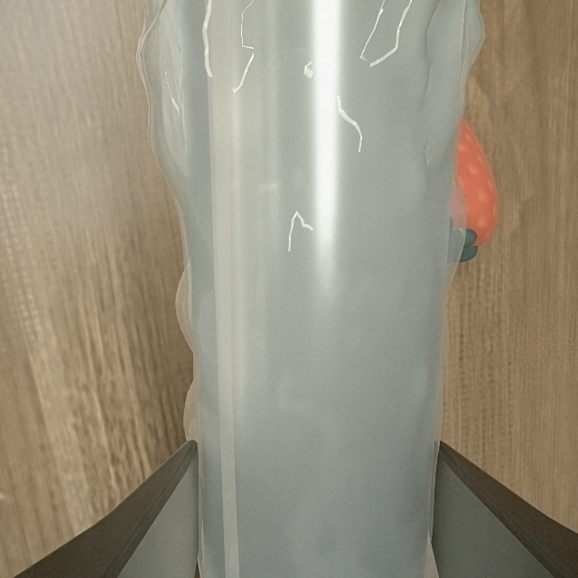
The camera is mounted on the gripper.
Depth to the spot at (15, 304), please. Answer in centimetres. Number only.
20
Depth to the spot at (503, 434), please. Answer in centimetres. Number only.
26
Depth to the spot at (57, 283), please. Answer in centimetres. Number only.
20
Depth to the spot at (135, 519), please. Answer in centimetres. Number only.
8
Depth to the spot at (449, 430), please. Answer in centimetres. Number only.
25
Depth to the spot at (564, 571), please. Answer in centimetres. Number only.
6
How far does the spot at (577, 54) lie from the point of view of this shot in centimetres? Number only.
22
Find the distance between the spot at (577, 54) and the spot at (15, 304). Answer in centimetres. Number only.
21
